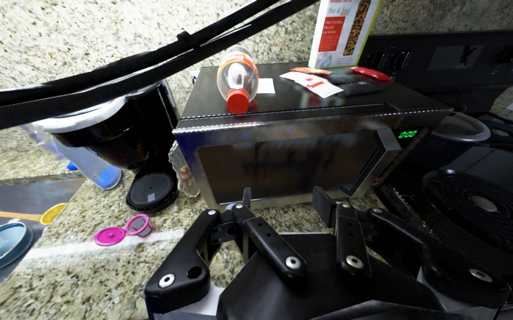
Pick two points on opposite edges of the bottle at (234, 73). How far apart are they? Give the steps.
Physical size: about 6.6 cm
Edge pixels: (217, 73), (258, 73)
Apparent size = 258 - 217 = 41 px
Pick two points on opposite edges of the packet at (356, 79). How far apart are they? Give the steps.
Physical size: about 12.1 cm
Edge pixels: (326, 79), (375, 79)
Apparent size = 375 - 326 = 49 px
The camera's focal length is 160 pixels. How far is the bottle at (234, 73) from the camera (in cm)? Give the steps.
Depth = focal length * physical size / apparent size = 160 * 6.6 / 41 = 25.8 cm
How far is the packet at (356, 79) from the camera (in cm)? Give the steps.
Depth = focal length * physical size / apparent size = 160 * 12.1 / 49 = 39.5 cm
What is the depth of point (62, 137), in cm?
25.6
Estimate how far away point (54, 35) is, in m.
0.44
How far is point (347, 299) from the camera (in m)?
0.06
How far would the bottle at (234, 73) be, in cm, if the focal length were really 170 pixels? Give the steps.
Depth = focal length * physical size / apparent size = 170 * 6.6 / 41 = 27.4 cm
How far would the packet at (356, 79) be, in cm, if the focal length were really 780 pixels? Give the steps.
Depth = focal length * physical size / apparent size = 780 * 12.1 / 49 = 192.6 cm
